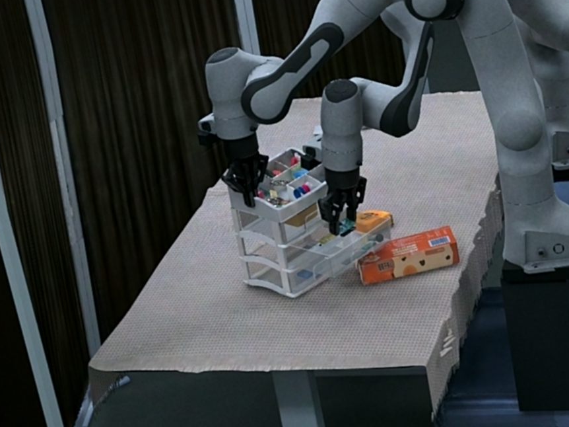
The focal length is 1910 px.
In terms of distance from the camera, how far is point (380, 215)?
434.1 cm

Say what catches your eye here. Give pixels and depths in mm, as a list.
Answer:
- orange cardboard food box [423, 254]: 4110 mm

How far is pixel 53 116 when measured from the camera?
4.958 metres

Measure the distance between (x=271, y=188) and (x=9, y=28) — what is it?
0.913m

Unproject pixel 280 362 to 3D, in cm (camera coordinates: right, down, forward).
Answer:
(-0.9, 30.2, 388.2)

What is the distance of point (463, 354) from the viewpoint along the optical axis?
14.736 ft

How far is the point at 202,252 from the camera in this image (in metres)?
4.406

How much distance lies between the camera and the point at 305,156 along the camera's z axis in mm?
4044

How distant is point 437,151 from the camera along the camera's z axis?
4.687m

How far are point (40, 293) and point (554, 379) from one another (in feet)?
4.547

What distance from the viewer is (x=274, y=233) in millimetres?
4071

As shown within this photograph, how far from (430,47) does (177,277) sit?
79.5cm

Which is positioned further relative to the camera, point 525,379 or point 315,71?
point 525,379

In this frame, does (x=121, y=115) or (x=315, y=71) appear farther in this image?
(x=121, y=115)

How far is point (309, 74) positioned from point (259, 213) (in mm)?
389

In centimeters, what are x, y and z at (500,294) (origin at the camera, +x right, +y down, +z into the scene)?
(52.9, 19.8, 468.5)

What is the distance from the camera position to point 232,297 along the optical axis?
4181 mm

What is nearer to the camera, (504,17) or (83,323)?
(504,17)
